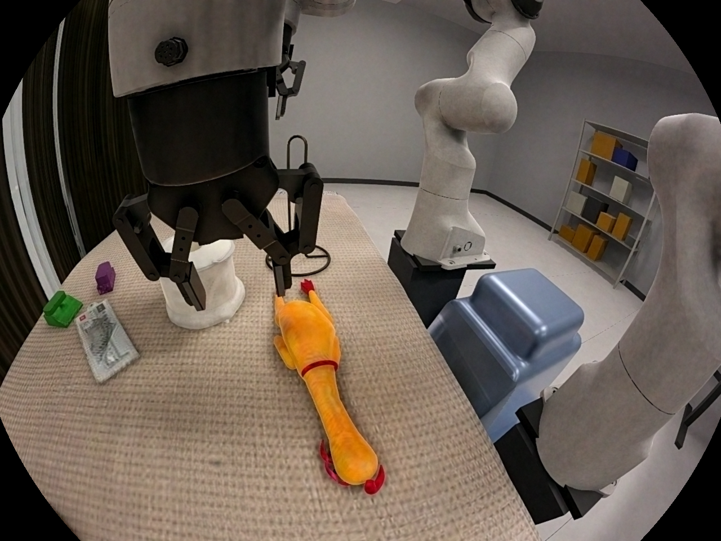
- What depth does the camera see the orange rubber chicken at pixel <301, 332> at? (Unit: meters)
- I'd estimate 0.288 m.
- What distance separates the green toy block at pixel <63, 303> from the camera? (Unit: meters)
- Around 0.261 m.
- Need to know if the spot at pixel <400, 261> is further from the camera than the purple toy block at pixel <102, 279>.
- yes
- Of the spot at pixel <232, 444> and the spot at pixel <371, 367>, which one is farther from the camera?
- The spot at pixel <371, 367>, it's more distant.
- the spot at pixel <379, 286> or the spot at pixel <254, 482> nearer to camera
- That would be the spot at pixel <254, 482>.
- Please report the distance between the lens and the spot at pixel <591, 436>. (Unit: meters)
- Depth: 0.155 m.
- How far away does the spot at pixel <326, 393> sit from the point where this was shot? (Unit: meters)
- Its depth is about 0.249 m.
